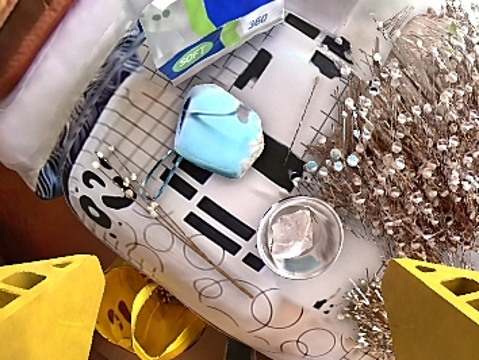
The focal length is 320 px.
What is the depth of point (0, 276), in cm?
6.4
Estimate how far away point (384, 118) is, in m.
0.31
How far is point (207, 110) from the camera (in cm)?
31.8
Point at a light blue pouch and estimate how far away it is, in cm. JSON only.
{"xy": [214, 121], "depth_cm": 31.7}
